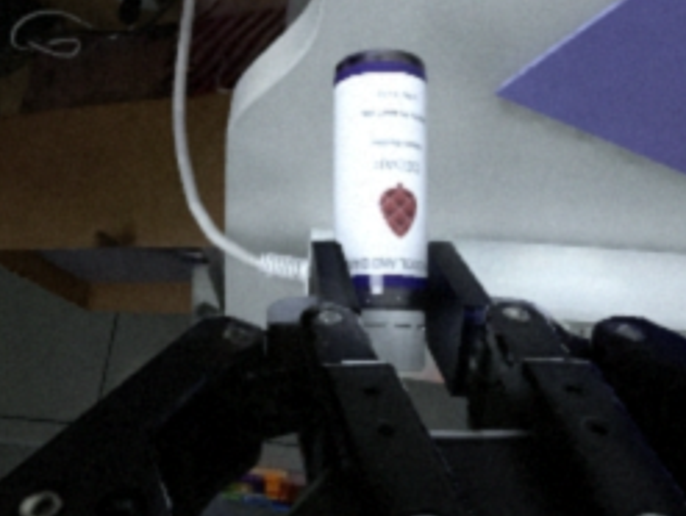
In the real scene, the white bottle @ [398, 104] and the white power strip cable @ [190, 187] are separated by 10.5 in, point to point.
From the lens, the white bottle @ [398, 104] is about 6.6 in away.
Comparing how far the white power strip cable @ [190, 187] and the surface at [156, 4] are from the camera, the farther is the surface at [156, 4].
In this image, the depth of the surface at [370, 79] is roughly 6.6 in.
